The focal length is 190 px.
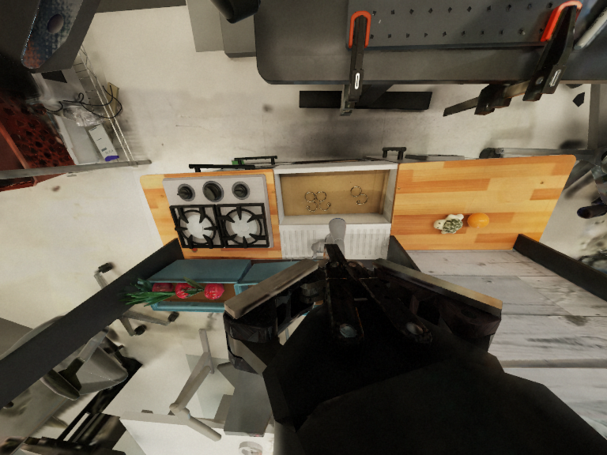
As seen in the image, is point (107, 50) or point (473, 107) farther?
point (107, 50)

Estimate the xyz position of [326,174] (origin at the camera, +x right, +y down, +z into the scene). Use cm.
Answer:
(7.1, -16.3, 58.2)

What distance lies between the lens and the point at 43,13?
8.3 centimetres

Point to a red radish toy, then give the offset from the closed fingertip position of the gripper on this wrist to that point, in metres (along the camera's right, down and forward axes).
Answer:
(215, 294), offset (-0.234, 0.136, 0.283)

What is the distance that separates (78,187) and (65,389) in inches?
43.73

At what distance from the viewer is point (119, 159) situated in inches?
44.34

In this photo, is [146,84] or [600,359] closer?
[600,359]

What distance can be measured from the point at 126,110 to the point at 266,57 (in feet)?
3.897

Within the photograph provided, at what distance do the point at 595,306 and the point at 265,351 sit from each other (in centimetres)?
63.4

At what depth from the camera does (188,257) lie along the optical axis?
647 mm

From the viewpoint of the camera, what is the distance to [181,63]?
0.920m

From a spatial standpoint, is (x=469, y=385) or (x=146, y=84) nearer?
(x=469, y=385)

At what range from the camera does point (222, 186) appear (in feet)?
1.726

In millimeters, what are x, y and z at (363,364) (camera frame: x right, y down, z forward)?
(20, 46, 64)

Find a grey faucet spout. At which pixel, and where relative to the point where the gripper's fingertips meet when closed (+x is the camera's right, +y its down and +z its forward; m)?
[337,233], offset (0.046, -0.012, 0.213)

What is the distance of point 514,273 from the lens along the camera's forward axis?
449 millimetres

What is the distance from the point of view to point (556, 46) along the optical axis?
0.256 m

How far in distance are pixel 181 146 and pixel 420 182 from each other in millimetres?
1192

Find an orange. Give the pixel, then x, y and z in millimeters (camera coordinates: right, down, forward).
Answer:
[476,223], at (439, -11, 485)

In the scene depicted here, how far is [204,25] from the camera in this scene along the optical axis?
855 mm
